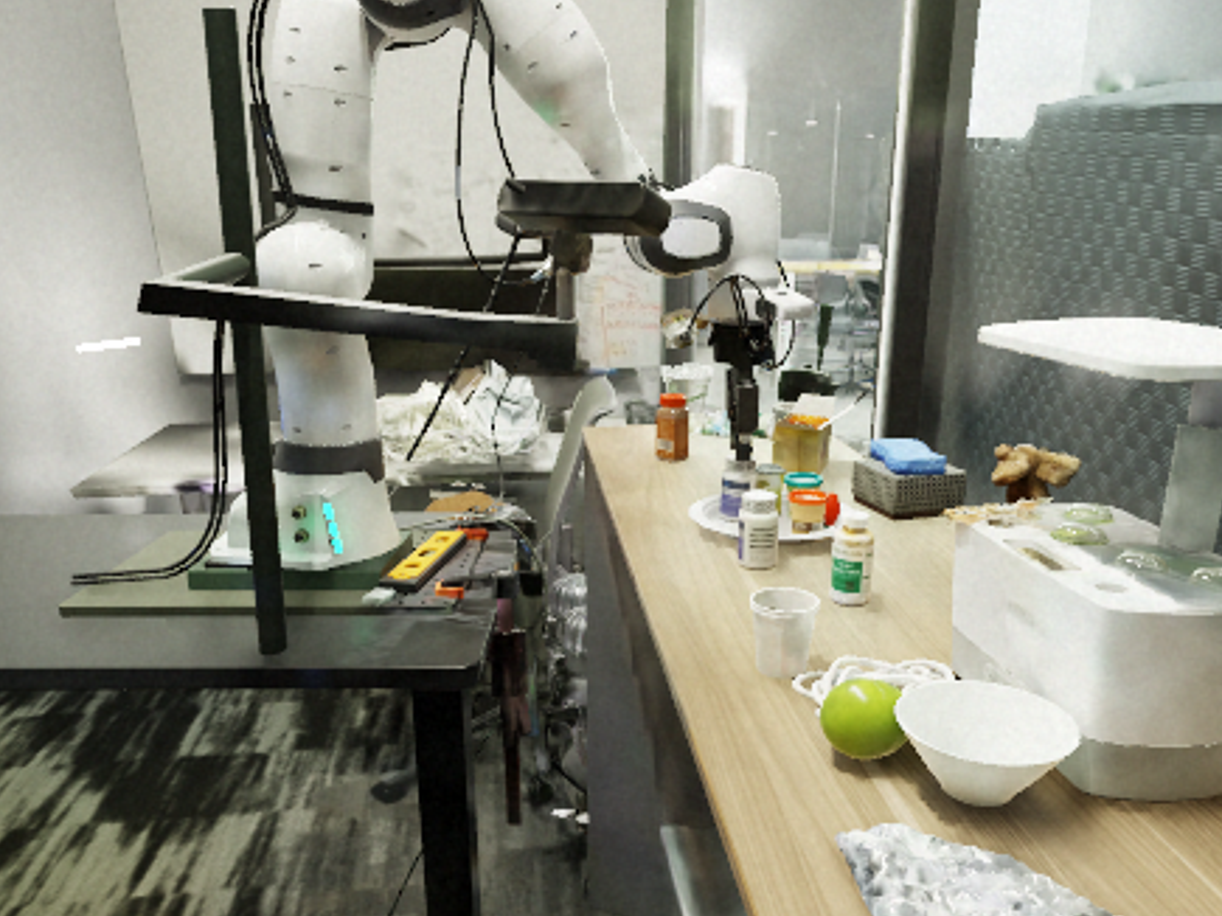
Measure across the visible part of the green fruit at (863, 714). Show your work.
True size ≈ 5.9 cm
Opposite edges: (863, 677), (863, 758)
Size in the image = 758 - 677 = 81 px
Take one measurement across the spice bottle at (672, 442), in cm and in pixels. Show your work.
True size ≈ 8.9 cm
Opposite edges: (672, 407), (672, 462)
Size in the image = 462 - 407 = 55 px
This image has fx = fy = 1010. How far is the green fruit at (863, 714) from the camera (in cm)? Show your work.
Depth = focal length × true size / size in the image = 1010 × 5.9 / 81 = 73.6 cm
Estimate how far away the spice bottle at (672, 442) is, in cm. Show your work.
Depth = focal length × true size / size in the image = 1010 × 8.9 / 55 = 163.4 cm
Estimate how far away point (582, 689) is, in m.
2.26
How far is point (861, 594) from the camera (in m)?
1.05
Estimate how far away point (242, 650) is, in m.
1.07
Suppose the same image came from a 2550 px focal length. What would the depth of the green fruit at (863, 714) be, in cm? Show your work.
Depth = focal length × true size / size in the image = 2550 × 5.9 / 81 = 185.7 cm
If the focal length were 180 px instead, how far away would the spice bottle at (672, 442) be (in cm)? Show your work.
Depth = focal length × true size / size in the image = 180 × 8.9 / 55 = 29.1 cm
